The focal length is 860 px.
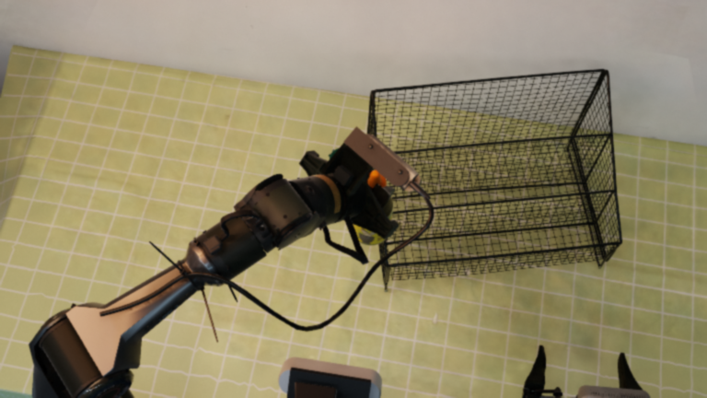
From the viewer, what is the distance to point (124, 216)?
1.413m

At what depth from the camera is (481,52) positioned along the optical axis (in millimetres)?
1351

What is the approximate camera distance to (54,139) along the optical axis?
1.475 meters

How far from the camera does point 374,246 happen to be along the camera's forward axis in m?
1.396

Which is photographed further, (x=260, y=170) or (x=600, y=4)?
(x=260, y=170)

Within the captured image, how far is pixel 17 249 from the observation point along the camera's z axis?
138.7 cm

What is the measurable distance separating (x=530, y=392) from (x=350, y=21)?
620 mm

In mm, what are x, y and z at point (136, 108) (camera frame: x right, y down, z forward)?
(-381, -159, 1504)

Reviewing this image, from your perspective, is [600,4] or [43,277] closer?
[600,4]

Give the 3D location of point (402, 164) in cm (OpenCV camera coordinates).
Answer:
(5.5, -3.8, 95.3)

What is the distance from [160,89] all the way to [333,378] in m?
0.923

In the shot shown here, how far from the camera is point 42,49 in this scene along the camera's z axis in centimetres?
155.7

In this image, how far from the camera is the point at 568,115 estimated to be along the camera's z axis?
1.473 m

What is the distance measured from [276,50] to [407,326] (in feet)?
1.666

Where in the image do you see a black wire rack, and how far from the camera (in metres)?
(604, 254), 1.327 metres

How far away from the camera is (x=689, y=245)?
140.4 cm

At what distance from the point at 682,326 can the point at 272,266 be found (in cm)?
65.6
